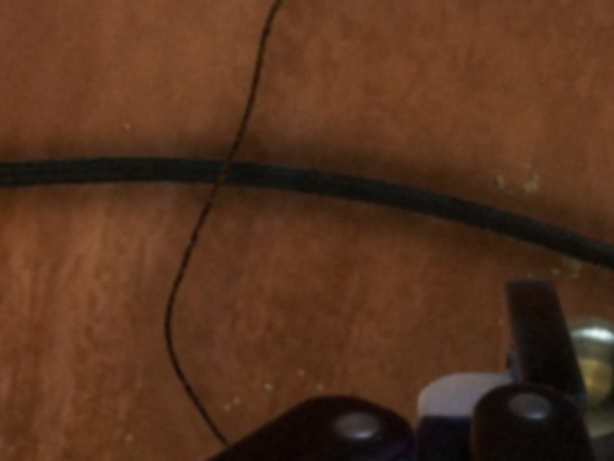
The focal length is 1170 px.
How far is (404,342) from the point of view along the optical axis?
0.263 meters

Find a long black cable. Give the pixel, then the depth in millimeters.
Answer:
(292, 182), 252 millimeters

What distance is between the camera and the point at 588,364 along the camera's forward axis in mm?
162

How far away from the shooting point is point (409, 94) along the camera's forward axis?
256 mm

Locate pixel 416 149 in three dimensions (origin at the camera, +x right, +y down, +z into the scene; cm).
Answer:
(2.4, -1.8, 25.7)

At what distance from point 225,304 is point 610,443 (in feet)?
0.294

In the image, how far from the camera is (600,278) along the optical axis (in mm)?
257

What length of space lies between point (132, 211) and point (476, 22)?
87 millimetres

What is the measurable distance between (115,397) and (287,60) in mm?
85

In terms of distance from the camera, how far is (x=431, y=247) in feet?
0.852

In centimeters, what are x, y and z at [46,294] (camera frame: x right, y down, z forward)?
(-5.8, 1.4, 26.9)

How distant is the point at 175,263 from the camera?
265 millimetres

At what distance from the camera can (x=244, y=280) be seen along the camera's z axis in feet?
0.868

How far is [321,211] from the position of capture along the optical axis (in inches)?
10.27
